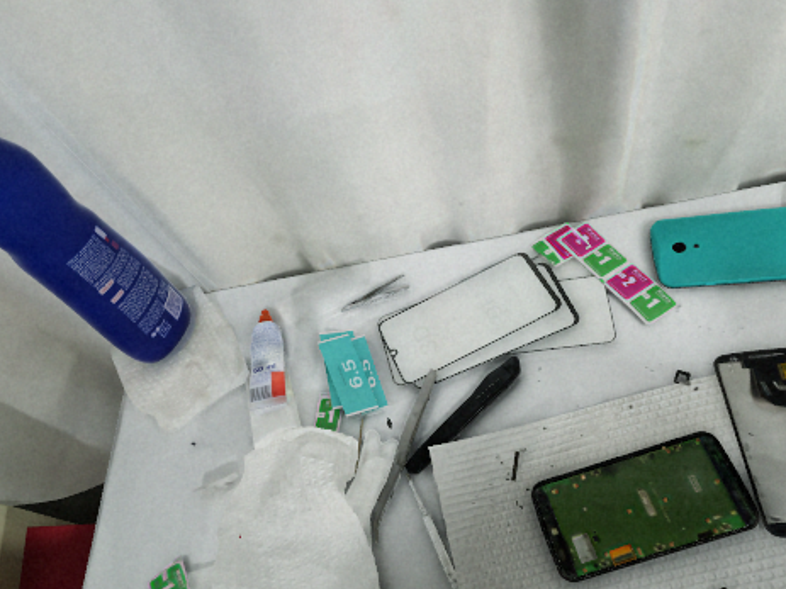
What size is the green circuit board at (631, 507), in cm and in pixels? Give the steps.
Actual size ≈ 13.4 cm
Opposite edges: (548, 533), (734, 477)
Size in pixels = √((734 - 548)² + (533 - 477)²) = 194 px
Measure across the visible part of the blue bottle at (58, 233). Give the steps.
Actual size ≈ 6.8 cm
Opposite edges: (27, 274), (82, 205)
Size in pixels = √((82 - 27)² + (274 - 205)²) = 88 px
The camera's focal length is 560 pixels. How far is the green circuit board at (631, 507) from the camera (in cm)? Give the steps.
Depth = focal length · actual size / size in pixels = 560 · 13.4 / 194 = 38.7 cm
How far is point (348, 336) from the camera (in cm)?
51.9
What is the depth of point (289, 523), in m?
0.441
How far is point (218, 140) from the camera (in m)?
0.444
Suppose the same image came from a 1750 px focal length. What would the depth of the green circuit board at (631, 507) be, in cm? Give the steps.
Depth = focal length · actual size / size in pixels = 1750 · 13.4 / 194 = 120.9 cm
